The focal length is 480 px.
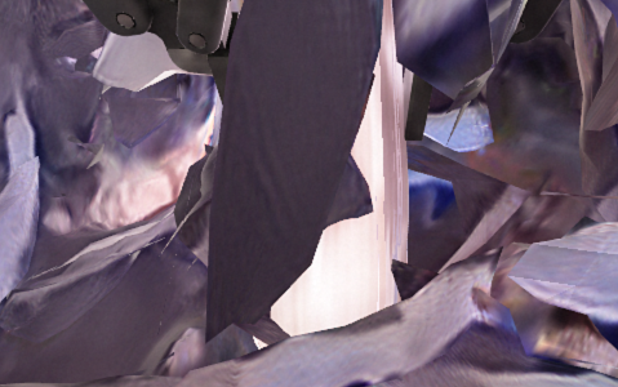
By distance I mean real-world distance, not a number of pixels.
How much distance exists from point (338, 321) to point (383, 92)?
75 mm

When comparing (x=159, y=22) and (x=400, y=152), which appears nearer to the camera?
(x=159, y=22)

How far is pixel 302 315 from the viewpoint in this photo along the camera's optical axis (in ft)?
0.470

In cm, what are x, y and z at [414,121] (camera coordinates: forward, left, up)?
(15.8, -3.6, 2.4)

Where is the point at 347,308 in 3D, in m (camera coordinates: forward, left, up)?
(0.141, -0.012, -0.035)

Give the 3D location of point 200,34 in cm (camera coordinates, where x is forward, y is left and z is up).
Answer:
(13.5, 2.9, 4.4)

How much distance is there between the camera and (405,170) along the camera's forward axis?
0.163m

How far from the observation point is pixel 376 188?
149mm

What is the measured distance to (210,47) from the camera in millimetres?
138

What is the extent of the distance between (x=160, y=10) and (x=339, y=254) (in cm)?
8.5

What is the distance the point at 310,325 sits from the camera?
14.3cm

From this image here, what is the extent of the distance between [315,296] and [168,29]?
0.088m

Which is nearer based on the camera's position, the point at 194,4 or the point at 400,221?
the point at 194,4

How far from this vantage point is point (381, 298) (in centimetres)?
14.5

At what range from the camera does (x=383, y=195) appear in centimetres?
15.1

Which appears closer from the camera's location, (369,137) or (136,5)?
(136,5)

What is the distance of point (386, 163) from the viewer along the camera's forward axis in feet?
0.502

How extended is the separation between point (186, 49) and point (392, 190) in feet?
0.250

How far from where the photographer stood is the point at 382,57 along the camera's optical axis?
159mm

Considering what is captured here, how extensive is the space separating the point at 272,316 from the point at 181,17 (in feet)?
0.293

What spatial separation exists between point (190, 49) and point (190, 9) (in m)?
0.014
